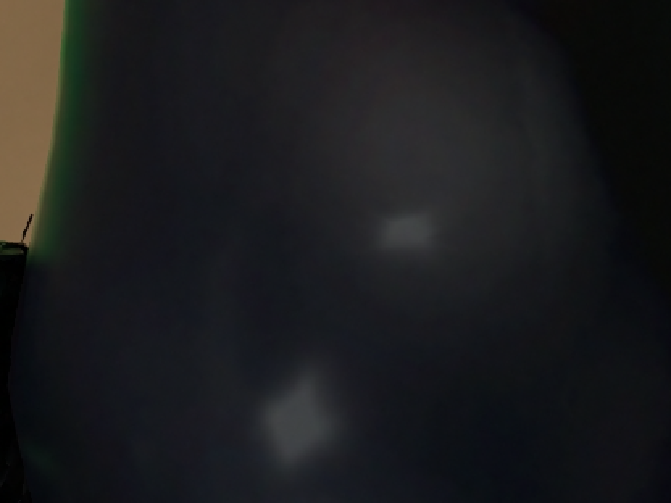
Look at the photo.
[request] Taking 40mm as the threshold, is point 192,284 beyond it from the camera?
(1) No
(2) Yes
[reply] 2
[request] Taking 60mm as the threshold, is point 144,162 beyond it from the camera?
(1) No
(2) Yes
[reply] 2
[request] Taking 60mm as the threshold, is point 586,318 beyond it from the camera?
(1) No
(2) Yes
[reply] 2
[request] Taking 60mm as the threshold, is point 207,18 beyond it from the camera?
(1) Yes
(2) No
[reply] 1
